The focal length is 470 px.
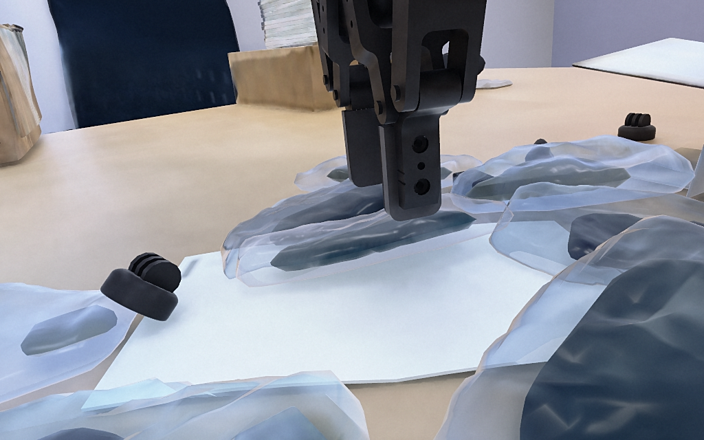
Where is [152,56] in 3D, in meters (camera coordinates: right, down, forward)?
(-0.565, -0.466, 1.336)

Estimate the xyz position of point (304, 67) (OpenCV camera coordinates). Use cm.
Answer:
(-7.6, -24.3, 74.6)

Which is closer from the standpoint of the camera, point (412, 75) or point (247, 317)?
point (412, 75)

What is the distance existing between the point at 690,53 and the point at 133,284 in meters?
0.343

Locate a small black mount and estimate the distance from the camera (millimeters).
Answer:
[641,130], 384 millimeters

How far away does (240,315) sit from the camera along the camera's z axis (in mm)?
184

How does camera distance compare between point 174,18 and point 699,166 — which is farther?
point 174,18

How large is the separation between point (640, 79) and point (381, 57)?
0.757 m

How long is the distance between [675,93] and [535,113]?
0.640 feet

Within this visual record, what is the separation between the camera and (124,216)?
1.104 feet

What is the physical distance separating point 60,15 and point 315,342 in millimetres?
1427

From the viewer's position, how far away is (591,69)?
278 mm

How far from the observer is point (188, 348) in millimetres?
167

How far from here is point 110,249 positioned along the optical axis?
277 mm

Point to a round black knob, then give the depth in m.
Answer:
[157,278], 0.180 m

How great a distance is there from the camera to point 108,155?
1.891 ft

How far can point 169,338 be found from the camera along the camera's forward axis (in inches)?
6.91

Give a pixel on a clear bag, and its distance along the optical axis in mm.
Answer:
[667, 167], 216 mm

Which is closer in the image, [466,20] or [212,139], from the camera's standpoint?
[466,20]

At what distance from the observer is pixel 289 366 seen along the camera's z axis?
15.2 cm
